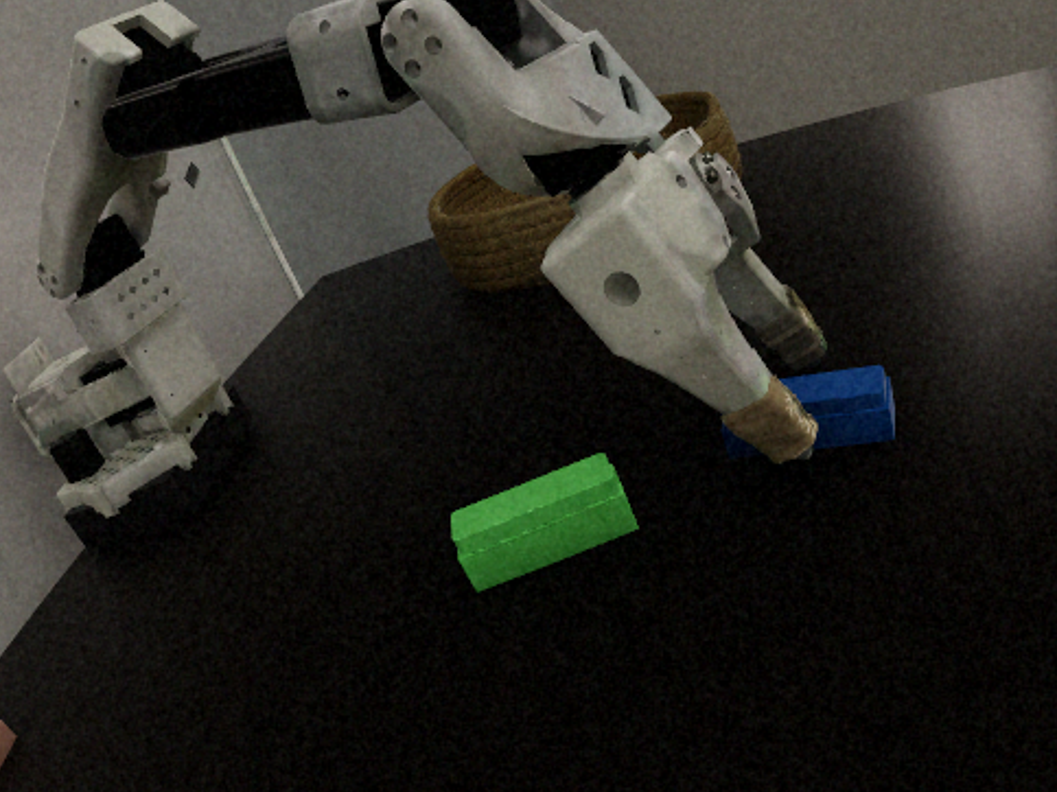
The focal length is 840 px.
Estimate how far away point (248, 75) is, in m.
0.235
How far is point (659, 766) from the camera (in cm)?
18.2
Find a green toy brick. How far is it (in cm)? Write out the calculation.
Position in the image: (561, 526)
Edge pixels: (457, 555), (623, 489)
Size in the image = √((623 − 457)² + (555 − 489)²) = 179 px
True size ≈ 5.6 cm
Distance from the camera = focal length × true size / size in the image = 840 × 5.6 / 179 = 26.3 cm
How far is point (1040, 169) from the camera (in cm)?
37.9
